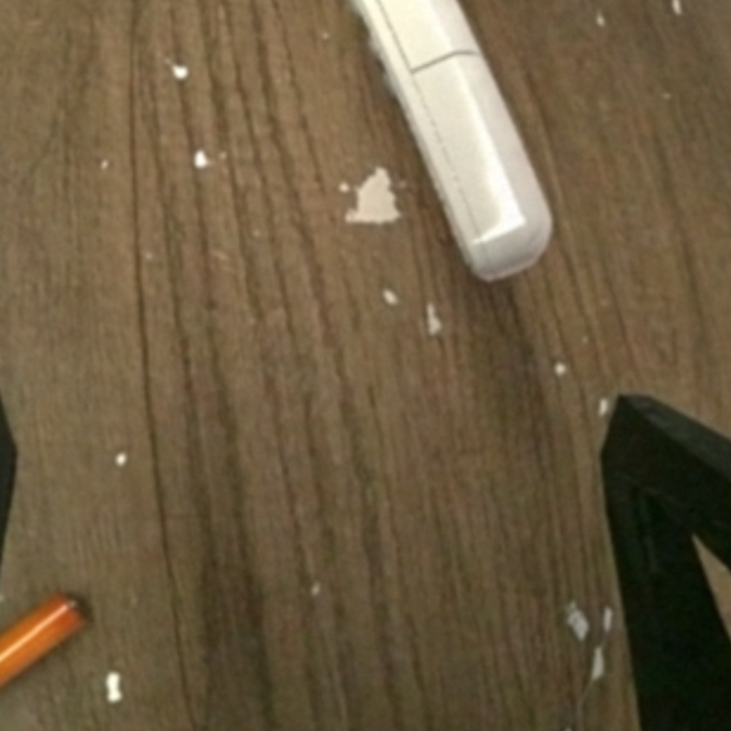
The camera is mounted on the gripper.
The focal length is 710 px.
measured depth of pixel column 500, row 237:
11.1 centimetres
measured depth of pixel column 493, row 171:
11.0 centimetres
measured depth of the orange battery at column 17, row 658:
16.1 centimetres
